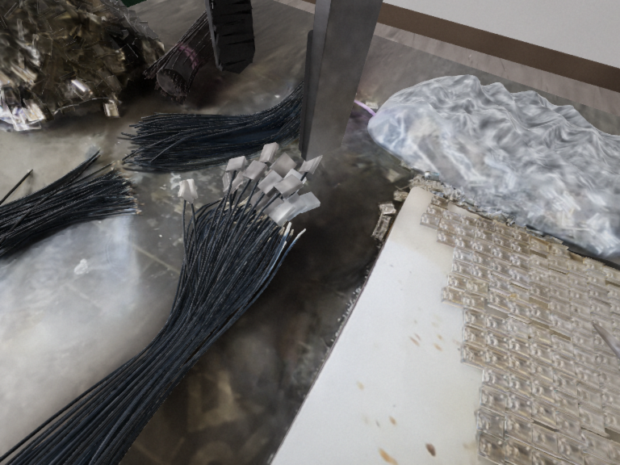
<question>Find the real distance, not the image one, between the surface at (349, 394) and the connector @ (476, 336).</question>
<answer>Around 104 millimeters, point to point.</answer>
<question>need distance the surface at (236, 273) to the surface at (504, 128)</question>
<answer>It comes to 346 millimeters.</answer>
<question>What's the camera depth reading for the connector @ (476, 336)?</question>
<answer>The depth is 219 millimeters.</answer>
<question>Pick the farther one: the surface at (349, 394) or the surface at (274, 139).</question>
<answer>The surface at (274, 139) is the farther one.</answer>
